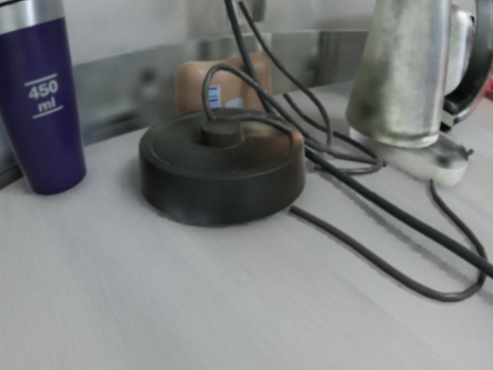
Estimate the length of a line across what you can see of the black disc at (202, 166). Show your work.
True size ≈ 13.4 cm
Opposite edges: (139, 166), (305, 166)
Apparent size = 305 - 139 = 166 px
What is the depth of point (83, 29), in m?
0.32
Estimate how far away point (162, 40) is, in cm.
38.3
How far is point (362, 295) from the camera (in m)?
0.20
